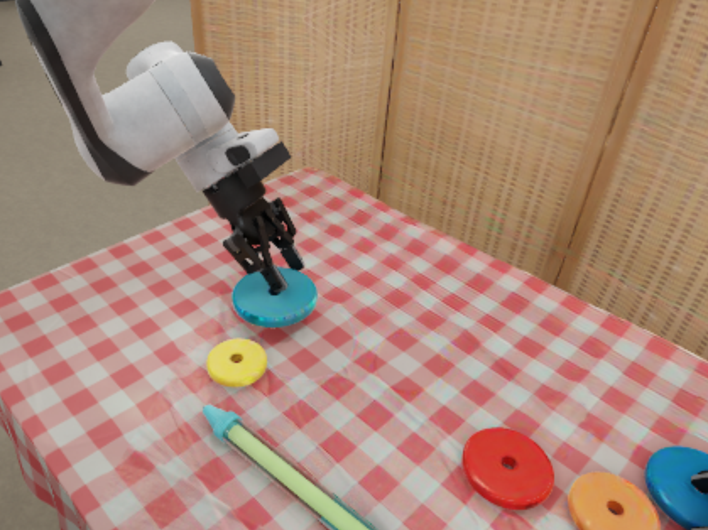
**Question:** How far is the teal ring disc at pixel (x=259, y=294) from me, looking through this camera?
Options: 55.1 cm | 159.5 cm | 111.9 cm | 78.5 cm
**Answer:** 78.5 cm

**Question:** What's farther from the viewpoint: the yellow ring disc at pixel (x=225, y=351) or the surface at (x=93, y=238)?
Options: the surface at (x=93, y=238) | the yellow ring disc at pixel (x=225, y=351)
**Answer:** the surface at (x=93, y=238)

**Question:** How far away does the red ring disc at pixel (x=495, y=486) sit from the point where this was shot?
Options: 43.7 cm | 61.6 cm
**Answer:** 61.6 cm

